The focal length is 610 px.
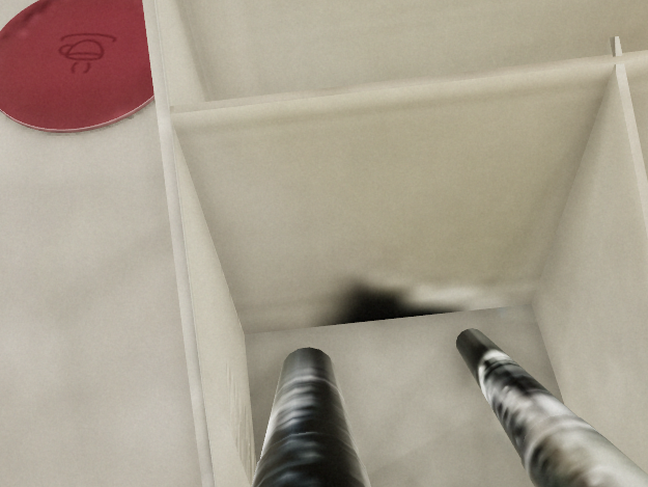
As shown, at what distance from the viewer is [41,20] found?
11.66 inches

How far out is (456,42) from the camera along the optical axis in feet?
0.668

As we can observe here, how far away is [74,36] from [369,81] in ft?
0.520

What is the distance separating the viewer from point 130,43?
287 mm

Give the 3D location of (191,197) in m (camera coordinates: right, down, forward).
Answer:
(-0.032, -0.011, 0.149)

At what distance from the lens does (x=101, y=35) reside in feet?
0.951

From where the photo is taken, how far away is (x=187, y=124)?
141 mm

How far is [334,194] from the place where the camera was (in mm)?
164

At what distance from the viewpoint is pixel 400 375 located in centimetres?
20.3

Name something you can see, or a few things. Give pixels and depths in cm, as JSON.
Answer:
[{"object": "black marker", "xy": [314, 482], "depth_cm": 10.4}, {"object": "red round coaster", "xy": [54, 65], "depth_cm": 28.1}]

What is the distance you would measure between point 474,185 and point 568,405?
3.19 inches

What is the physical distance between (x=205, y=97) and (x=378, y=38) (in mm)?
58

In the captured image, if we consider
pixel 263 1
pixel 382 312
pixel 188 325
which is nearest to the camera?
pixel 188 325

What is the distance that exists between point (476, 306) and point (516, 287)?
1.5cm

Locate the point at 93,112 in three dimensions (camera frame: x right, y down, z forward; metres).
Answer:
(-0.099, -0.056, 0.266)

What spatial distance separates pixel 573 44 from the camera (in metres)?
0.214

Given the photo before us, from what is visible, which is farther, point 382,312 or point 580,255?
point 382,312
